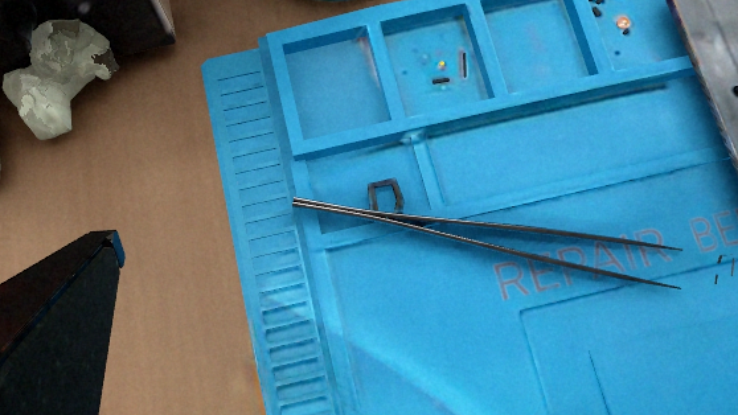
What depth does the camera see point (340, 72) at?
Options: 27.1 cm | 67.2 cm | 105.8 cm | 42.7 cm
27.1 cm
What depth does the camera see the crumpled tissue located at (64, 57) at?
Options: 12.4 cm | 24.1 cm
24.1 cm
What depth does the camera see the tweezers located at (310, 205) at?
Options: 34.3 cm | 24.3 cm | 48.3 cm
24.3 cm
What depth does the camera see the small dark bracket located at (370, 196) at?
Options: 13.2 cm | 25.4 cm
25.4 cm
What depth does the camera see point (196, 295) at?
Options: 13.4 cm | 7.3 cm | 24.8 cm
24.8 cm
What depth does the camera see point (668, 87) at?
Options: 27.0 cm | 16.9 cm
27.0 cm
